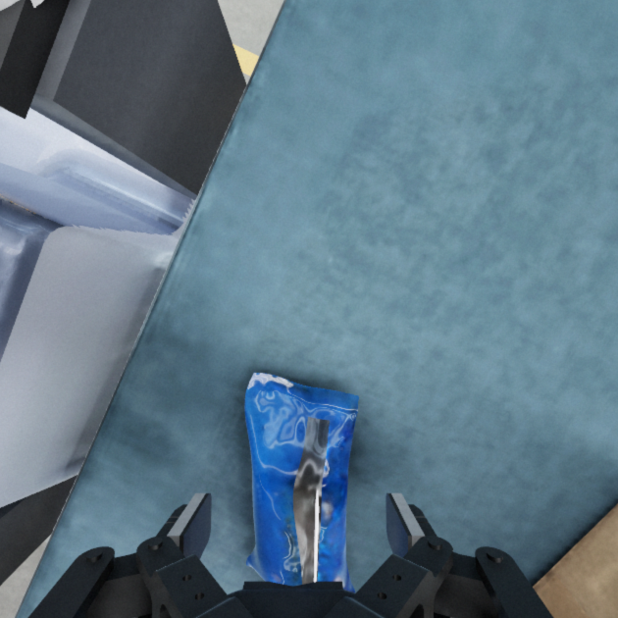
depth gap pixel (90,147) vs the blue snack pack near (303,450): 43.8 centimeters
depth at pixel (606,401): 19.5 centimeters
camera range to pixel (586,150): 18.0 centimeters
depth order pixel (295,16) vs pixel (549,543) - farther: Pixel (549,543)
